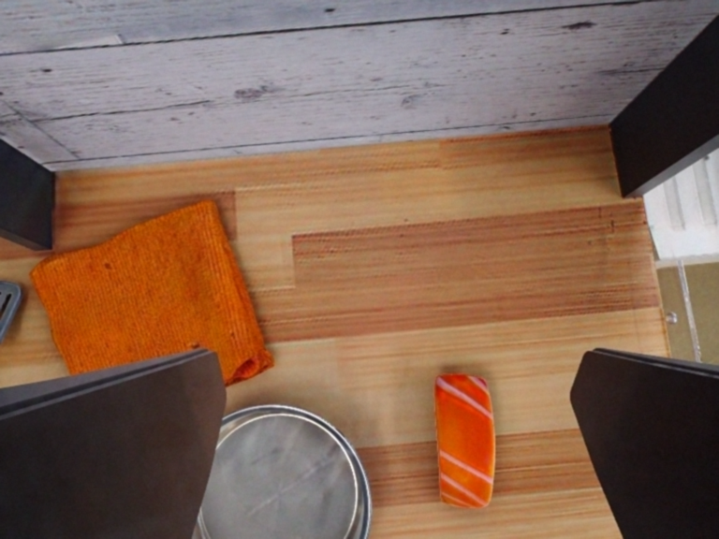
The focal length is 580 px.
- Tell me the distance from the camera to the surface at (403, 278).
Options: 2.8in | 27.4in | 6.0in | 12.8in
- 12.8in
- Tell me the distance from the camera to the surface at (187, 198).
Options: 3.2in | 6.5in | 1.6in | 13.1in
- 13.1in
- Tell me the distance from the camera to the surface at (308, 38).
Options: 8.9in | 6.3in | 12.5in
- 8.9in
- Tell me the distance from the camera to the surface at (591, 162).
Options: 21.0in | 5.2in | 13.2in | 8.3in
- 13.2in
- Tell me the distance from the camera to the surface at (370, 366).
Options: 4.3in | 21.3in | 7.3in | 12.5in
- 12.5in
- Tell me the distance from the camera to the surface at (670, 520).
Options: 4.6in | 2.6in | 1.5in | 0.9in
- 2.6in
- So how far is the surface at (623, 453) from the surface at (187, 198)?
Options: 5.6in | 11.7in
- 11.7in
